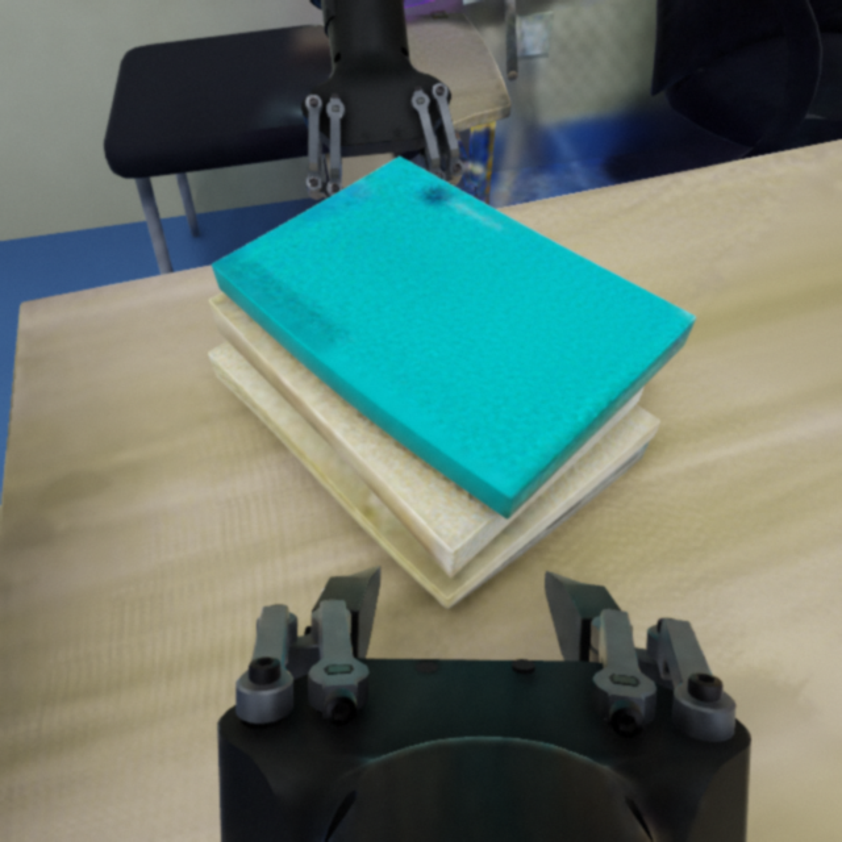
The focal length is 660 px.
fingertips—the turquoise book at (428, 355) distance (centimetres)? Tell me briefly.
Approximately 10.0 centimetres.
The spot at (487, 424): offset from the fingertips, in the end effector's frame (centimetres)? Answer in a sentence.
It's 1.1 centimetres to the right, 5.0 centimetres up and 3.7 centimetres forward.
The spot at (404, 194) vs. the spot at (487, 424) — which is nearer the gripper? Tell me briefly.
Looks like the spot at (487, 424).
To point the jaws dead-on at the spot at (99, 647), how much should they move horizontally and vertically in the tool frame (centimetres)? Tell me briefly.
About 16.3 centimetres to the left and 5.5 centimetres down.
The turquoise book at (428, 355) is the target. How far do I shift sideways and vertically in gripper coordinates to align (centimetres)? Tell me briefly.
Shift 1.4 centimetres to the left and 7.7 centimetres up.
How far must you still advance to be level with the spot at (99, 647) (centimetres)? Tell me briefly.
Roughly 5.8 centimetres ahead of the tips.
